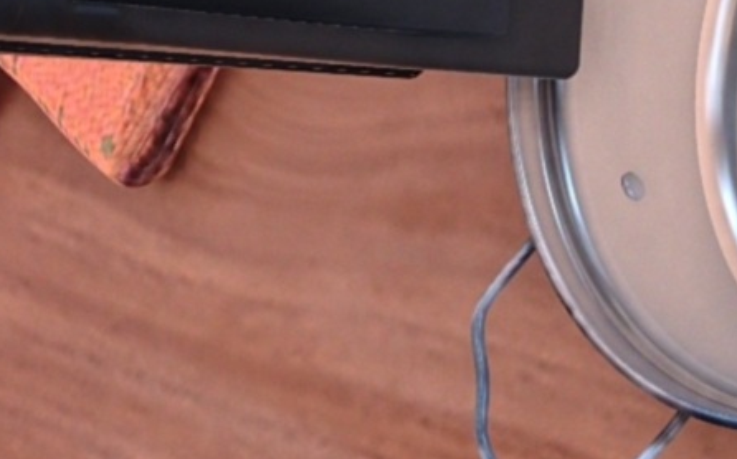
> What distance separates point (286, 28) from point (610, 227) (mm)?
It's about 56 millimetres.
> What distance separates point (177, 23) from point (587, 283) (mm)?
It's about 68 millimetres.
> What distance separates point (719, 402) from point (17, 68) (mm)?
It's about 169 millimetres.
